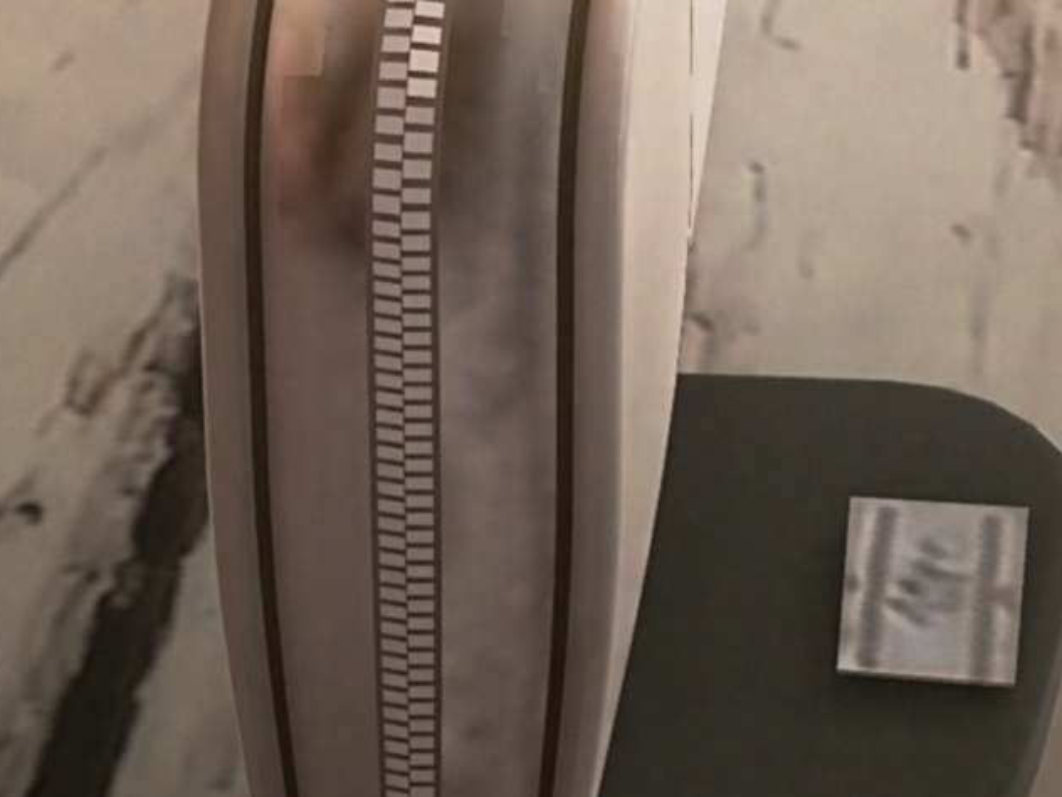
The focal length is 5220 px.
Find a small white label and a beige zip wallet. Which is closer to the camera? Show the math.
Small white label: pixel (940, 564), depth ≈ 40.4 cm
Beige zip wallet: pixel (368, 251), depth ≈ 31.1 cm
Comparison: 31.1 < 40.4
Answer: beige zip wallet
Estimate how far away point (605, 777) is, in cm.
38.6
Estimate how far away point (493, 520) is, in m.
0.319
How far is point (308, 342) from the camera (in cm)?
31.5
